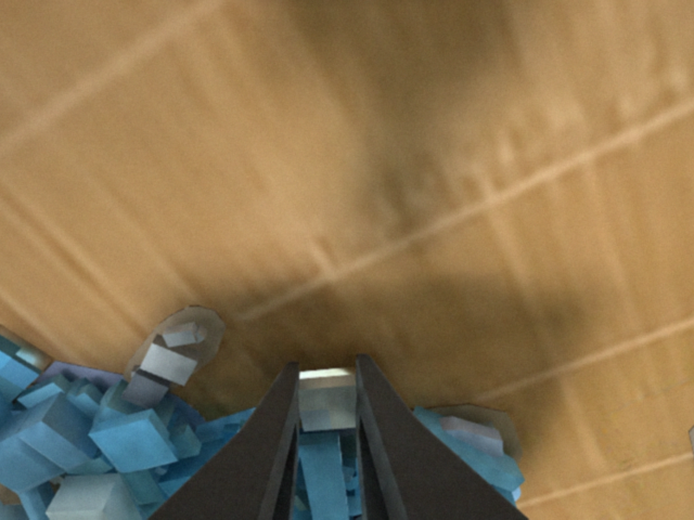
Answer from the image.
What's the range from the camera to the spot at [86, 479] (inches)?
4.4in
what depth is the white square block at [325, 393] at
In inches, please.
4.2in
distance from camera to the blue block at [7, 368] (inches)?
4.1in
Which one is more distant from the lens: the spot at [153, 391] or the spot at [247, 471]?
The spot at [153, 391]
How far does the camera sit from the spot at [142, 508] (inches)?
4.6in
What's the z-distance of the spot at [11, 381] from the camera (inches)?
4.2in
